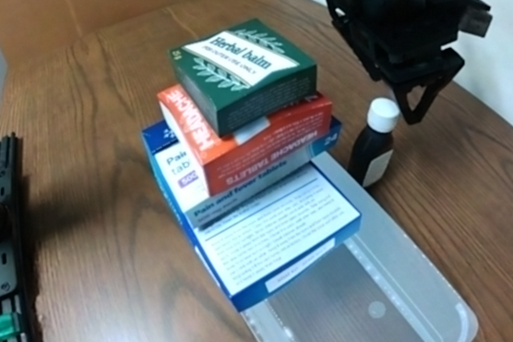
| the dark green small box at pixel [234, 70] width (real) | 6.7 centimetres |
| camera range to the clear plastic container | 16.7 centimetres |
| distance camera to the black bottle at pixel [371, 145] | 30.8 centimetres |
